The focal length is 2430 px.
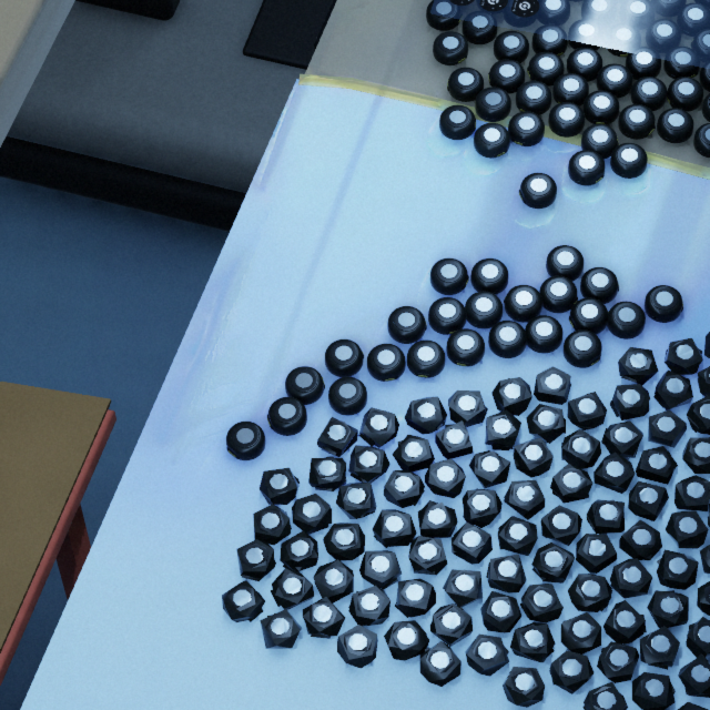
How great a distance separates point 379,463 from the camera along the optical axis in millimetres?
1817

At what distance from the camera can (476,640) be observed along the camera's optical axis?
1.740 m

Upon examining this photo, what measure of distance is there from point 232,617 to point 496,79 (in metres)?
0.526

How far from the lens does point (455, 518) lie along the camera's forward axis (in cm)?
179.7

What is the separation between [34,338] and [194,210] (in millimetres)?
235

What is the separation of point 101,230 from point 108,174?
0.371 feet

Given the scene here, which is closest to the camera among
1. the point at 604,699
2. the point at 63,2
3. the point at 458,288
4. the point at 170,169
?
the point at 63,2

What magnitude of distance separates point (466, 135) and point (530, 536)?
0.373 metres

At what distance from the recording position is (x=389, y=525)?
178.9 centimetres

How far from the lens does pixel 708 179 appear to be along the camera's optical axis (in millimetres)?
1962

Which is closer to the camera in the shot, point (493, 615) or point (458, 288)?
point (493, 615)

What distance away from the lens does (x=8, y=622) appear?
2.062 metres

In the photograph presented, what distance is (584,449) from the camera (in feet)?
5.968

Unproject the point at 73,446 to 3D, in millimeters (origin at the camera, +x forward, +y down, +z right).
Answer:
(2152, 81, -249)

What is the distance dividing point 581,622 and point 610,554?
60 mm

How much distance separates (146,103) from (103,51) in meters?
0.091

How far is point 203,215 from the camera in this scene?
9.036 ft

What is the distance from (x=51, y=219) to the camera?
2862mm

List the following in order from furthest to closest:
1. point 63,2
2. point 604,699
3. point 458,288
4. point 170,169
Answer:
1. point 170,169
2. point 458,288
3. point 604,699
4. point 63,2

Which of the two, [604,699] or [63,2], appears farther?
[604,699]

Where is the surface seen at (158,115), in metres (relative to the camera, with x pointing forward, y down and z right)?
(2.685, -0.264, -0.217)

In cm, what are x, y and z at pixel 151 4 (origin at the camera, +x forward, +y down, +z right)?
(273.3, -39.3, -22.9)
